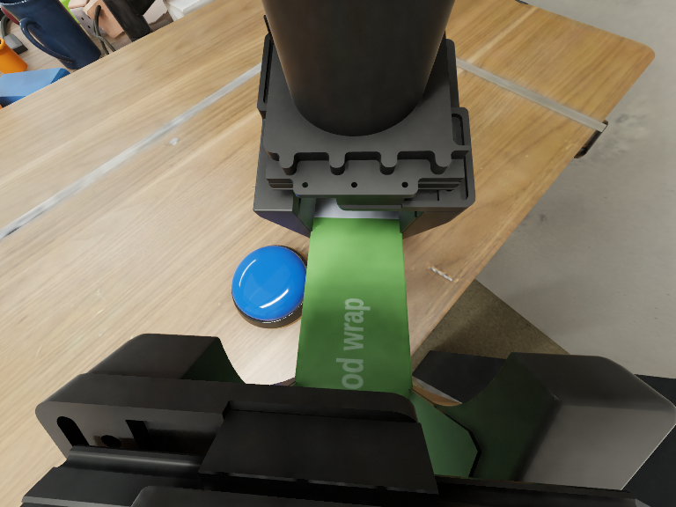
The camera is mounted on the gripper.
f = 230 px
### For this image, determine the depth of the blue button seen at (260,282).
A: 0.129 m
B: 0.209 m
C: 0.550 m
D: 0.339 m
B

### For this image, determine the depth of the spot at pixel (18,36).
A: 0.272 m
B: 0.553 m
B

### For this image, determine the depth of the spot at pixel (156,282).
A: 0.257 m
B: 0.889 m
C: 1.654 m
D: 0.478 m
A

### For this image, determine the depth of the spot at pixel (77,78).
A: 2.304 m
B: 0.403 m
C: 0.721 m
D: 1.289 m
B

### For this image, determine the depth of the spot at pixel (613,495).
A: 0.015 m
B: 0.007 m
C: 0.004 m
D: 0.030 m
D

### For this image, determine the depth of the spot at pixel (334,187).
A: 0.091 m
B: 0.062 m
A

